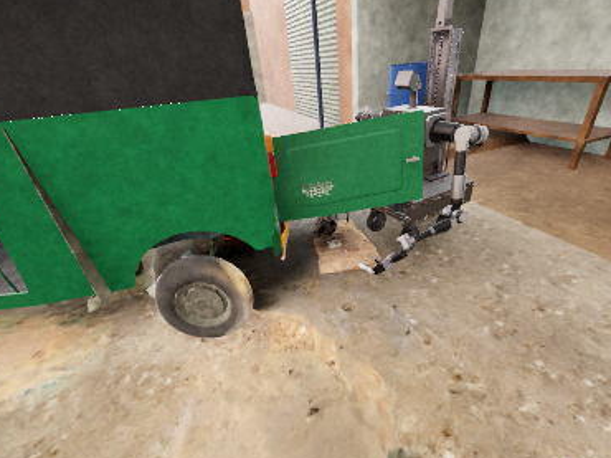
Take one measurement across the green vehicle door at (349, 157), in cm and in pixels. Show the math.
True span ≈ 41.2 cm
Edges: (343, 124), (359, 209)
Apparent span = sqrt((359 - 343)^2 + (209 - 124)^2) = 86 px
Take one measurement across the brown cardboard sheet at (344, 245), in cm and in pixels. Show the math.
True span ≈ 36.8 cm
Edges: (317, 251), (369, 241)
Apparent span = sqrt((369 - 317)^2 + (251 - 241)^2) = 53 px
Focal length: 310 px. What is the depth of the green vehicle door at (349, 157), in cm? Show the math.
Distance = focal length * true span / apparent span = 310 * 41.2 / 86 = 148.5 cm
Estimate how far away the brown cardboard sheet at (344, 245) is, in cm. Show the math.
Distance = focal length * true span / apparent span = 310 * 36.8 / 53 = 215.2 cm
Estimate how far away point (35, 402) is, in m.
1.338
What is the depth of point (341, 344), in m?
1.395
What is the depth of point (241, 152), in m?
1.170
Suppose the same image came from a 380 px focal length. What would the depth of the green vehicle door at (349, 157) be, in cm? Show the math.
Distance = focal length * true span / apparent span = 380 * 41.2 / 86 = 182.0 cm
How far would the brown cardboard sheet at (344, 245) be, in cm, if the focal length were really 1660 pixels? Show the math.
Distance = focal length * true span / apparent span = 1660 * 36.8 / 53 = 1152.6 cm
